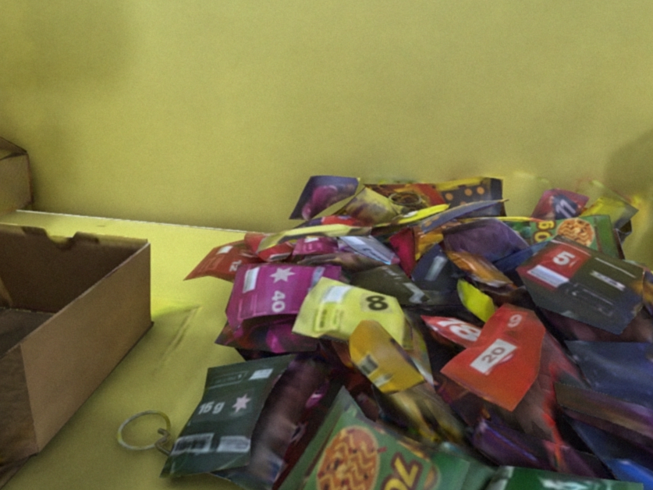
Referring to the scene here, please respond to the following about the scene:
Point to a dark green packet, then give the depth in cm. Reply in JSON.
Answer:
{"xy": [228, 417], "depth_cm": 21.2}

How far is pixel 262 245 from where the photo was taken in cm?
27.7

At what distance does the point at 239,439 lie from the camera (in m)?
0.20

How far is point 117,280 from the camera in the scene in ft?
0.85

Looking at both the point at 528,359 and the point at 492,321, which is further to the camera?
the point at 492,321

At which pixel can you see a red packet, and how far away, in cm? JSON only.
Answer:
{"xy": [517, 343], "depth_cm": 18.9}

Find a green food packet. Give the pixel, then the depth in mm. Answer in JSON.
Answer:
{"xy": [378, 486], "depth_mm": 175}

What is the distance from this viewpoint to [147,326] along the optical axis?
304 mm

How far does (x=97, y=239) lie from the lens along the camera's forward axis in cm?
29.9

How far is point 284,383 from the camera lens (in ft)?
0.76

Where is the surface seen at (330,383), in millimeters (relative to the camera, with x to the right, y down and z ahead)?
(2, 64, 231)

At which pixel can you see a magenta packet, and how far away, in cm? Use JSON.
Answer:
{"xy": [257, 288], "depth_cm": 26.9}

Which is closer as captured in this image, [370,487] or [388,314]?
[370,487]

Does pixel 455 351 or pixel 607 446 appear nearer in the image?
pixel 607 446

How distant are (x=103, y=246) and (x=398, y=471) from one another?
21.4 cm

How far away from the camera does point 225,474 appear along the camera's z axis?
0.20 metres

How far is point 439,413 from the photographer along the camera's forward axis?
18.2 centimetres

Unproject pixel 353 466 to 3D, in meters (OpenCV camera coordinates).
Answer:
(0.010, 0.081, 0.182)

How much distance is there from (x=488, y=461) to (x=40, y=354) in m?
0.18

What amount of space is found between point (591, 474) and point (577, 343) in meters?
0.08

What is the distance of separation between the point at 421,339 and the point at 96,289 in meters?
0.15
